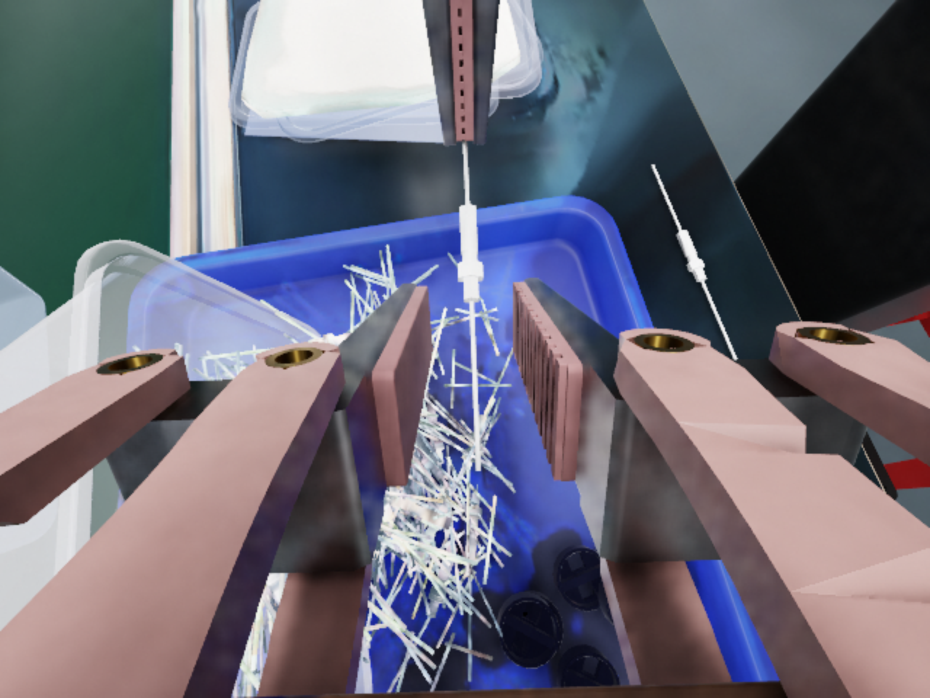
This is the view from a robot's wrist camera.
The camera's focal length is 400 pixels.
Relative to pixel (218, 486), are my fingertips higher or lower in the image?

higher

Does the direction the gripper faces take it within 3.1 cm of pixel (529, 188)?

no

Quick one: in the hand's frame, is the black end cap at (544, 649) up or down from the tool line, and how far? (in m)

down 0.150 m

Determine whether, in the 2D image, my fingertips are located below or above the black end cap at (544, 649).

above

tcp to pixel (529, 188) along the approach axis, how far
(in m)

0.180 m

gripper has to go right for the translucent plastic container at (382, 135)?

no

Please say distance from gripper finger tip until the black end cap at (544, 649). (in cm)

15.4 cm

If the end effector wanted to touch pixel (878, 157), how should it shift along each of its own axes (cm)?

right 22.8 cm, then up 5.1 cm, then forward 14.2 cm

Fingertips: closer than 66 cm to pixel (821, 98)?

yes

